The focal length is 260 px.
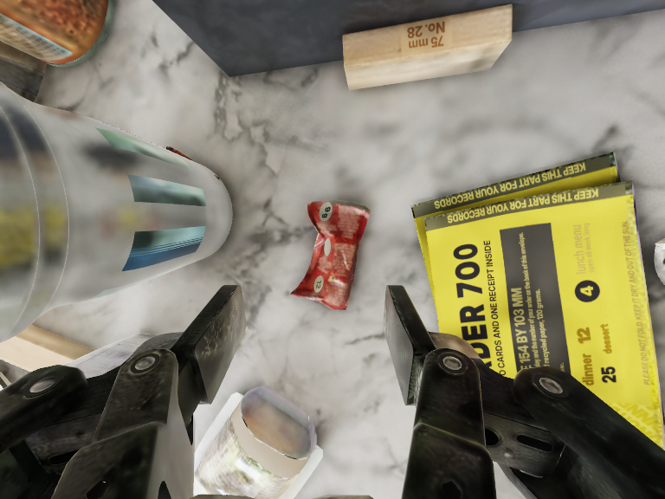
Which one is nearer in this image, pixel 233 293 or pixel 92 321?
pixel 233 293

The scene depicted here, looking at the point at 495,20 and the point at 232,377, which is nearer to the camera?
the point at 495,20

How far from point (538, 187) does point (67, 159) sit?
200mm

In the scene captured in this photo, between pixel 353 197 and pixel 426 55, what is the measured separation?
77 mm

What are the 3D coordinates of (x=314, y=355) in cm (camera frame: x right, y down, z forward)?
(-1.2, 7.1, 17.8)

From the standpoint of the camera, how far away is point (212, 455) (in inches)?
6.99

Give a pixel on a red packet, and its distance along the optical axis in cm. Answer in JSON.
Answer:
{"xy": [324, 287], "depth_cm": 15.8}

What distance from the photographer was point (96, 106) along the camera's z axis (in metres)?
0.182

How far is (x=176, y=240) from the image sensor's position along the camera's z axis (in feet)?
0.402

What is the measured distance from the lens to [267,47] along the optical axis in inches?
5.45

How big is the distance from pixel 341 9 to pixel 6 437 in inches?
6.57

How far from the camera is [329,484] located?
0.618 feet

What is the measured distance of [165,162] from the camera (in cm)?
12.1

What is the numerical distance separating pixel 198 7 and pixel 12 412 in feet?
0.482

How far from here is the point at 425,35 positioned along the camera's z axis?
0.402ft

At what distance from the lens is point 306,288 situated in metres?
0.163

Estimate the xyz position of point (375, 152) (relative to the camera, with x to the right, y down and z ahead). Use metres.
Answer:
(0.025, -0.057, 0.157)

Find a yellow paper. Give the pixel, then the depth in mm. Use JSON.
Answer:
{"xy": [610, 174], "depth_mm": 137}

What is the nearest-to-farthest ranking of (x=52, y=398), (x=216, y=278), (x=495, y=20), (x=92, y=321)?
(x=52, y=398) → (x=495, y=20) → (x=216, y=278) → (x=92, y=321)
